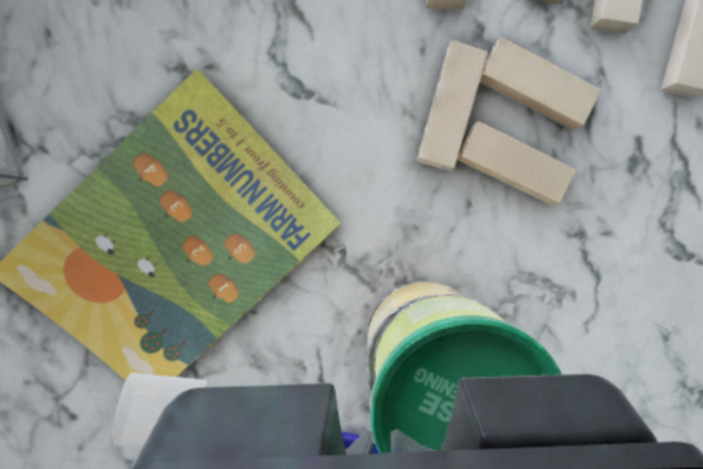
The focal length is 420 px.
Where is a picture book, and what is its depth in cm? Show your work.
Location: (154, 238)
Endpoints: (74, 336), (268, 145)
Span in the image = sqrt((268 - 74)^2 + (336 - 145)^2) = 272 px
Actual span ≈ 18.9 cm
Depth = focal length * actual span / span in the image = 420 * 18.9 / 272 = 29.2 cm
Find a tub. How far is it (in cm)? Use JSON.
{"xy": [421, 290], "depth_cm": 26.6}
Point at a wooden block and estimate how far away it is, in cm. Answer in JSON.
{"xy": [508, 76], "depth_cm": 26.8}
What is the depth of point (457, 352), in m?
0.179
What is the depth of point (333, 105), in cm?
28.1
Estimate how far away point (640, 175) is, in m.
0.297
